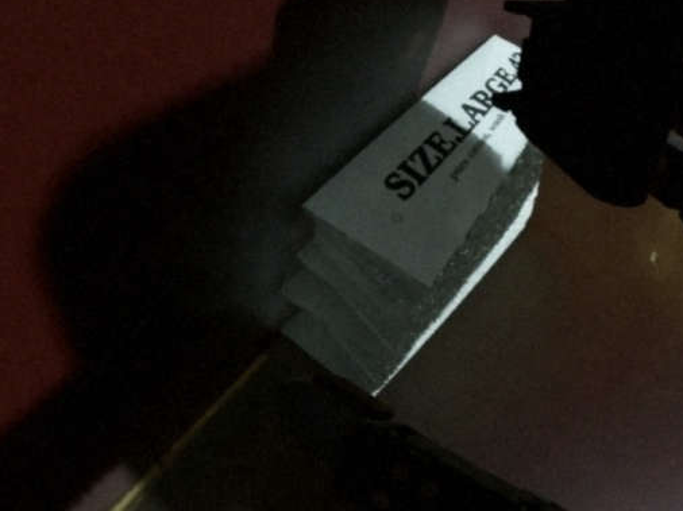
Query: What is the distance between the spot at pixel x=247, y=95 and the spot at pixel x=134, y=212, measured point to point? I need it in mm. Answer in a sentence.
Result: Taking depth into account, the spot at pixel x=247, y=95 and the spot at pixel x=134, y=212 are 28 millimetres apart.
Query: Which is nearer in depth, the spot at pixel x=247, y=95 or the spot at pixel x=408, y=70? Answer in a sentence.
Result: Of the spot at pixel x=247, y=95 and the spot at pixel x=408, y=70, the camera is closer to the spot at pixel x=247, y=95.
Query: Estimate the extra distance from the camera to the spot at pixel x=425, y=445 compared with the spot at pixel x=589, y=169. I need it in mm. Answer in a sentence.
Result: Depth-wise, the spot at pixel x=425, y=445 exceeds the spot at pixel x=589, y=169 by 46 millimetres.
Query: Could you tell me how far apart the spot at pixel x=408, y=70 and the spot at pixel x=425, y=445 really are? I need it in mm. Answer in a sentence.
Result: As the crow flies, the spot at pixel x=408, y=70 to the spot at pixel x=425, y=445 is 101 millimetres.
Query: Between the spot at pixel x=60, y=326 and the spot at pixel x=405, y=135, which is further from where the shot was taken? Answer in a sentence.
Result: Between the spot at pixel x=60, y=326 and the spot at pixel x=405, y=135, the one that lies farther from the camera is the spot at pixel x=405, y=135.
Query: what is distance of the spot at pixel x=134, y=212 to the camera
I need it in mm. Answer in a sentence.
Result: The distance between the camera and the spot at pixel x=134, y=212 comes out to 77 millimetres.
